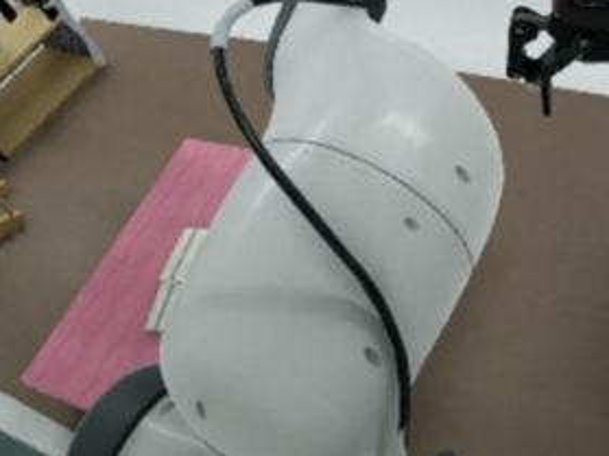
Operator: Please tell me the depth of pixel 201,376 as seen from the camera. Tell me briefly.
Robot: The distance between the lens and pixel 201,376 is 290 millimeters.
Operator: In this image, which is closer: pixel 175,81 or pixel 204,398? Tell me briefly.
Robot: Between pixel 204,398 and pixel 175,81, the nearer to the camera turns out to be pixel 204,398.
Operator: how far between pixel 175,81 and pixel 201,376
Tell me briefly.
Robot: Going straight from pixel 175,81 to pixel 201,376 covers 1315 millimeters.
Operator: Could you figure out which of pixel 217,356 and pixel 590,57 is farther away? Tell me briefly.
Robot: Comparing pixel 590,57 and pixel 217,356, the more distant object is pixel 590,57.
